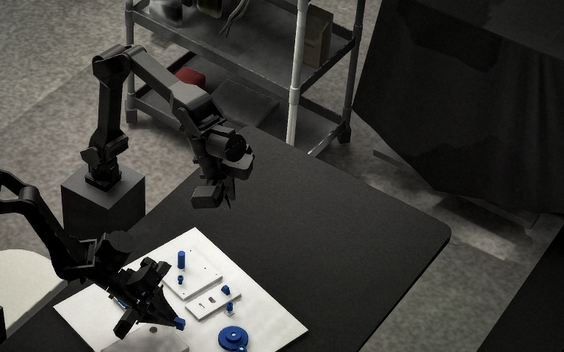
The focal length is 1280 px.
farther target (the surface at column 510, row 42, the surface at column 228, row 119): The surface at column 228, row 119.
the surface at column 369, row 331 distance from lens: 2.72 m.
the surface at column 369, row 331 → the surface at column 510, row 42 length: 1.26 m.
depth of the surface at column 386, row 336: 3.81 m.
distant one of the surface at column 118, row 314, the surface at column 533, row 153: The surface at column 533, row 153.
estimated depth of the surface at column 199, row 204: 2.62 m.
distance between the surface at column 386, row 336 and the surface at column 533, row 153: 0.70 m.
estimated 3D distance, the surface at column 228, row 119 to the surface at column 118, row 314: 1.69 m.
